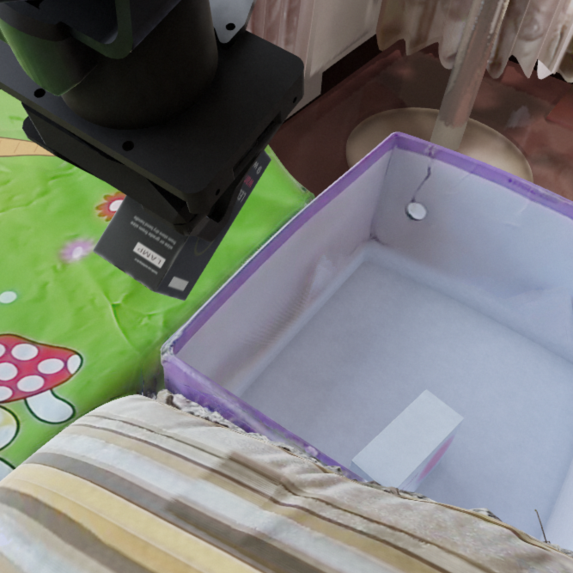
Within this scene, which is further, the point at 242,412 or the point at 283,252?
the point at 283,252

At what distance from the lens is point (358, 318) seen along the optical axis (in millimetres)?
624

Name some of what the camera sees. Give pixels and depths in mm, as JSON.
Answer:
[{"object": "large white carton", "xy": [395, 461], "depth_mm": 455}]

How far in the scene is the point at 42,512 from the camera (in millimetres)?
266

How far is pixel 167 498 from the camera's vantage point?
0.263 metres

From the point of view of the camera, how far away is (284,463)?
0.950 ft

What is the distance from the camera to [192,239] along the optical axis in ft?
1.016

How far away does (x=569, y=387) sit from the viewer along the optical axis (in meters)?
0.595

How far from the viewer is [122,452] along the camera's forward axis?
29.5 cm

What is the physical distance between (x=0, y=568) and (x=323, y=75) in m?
1.620

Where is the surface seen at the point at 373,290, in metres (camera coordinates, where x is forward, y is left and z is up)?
(0.650, -0.081, -0.004)

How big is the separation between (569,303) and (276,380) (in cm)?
25.4

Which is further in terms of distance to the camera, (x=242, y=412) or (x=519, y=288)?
(x=519, y=288)

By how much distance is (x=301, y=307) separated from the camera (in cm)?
58.0

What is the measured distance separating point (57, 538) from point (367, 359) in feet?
1.230

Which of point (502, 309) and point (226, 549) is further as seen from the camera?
point (502, 309)

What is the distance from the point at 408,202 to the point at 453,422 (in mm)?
217

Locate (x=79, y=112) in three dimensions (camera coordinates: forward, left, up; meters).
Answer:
(0.228, 0.069, 0.058)
